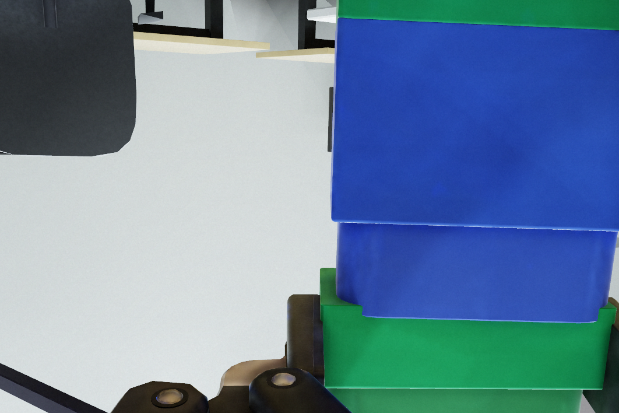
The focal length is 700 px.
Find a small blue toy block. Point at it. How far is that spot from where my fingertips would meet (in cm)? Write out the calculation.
Where the fingertips would meet: pixel (448, 327), depth ≈ 17.1 cm
Small blue toy block: pixel (556, 132), depth ≈ 13.5 cm
Forward = object depth − fingertip depth = 13.5 − 17.1 = -3.6 cm
Right of the fingertips ≈ 1.6 cm
Down from the fingertips ≈ -3.9 cm
Distance = √(forward² + right² + down²) = √((-3.6)² + 1.6² + (-3.9)²) = 5.5 cm
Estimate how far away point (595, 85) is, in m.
0.133
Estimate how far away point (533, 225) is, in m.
0.140
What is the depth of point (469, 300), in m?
0.146
